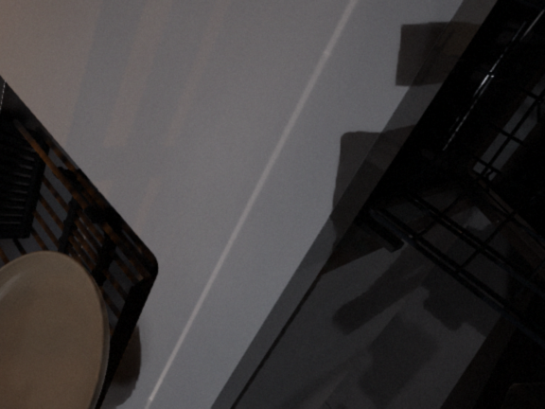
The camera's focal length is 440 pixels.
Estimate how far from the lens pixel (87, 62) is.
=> Approx. 37.0 centimeters
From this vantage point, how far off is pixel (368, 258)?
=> Approx. 46.9 centimeters
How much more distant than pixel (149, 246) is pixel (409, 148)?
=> Approx. 55.3 centimeters
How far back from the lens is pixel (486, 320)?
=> Approx. 100.2 centimeters
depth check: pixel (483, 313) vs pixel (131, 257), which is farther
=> Pixel (483, 313)
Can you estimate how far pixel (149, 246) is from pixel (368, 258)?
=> Approx. 23.5 centimeters
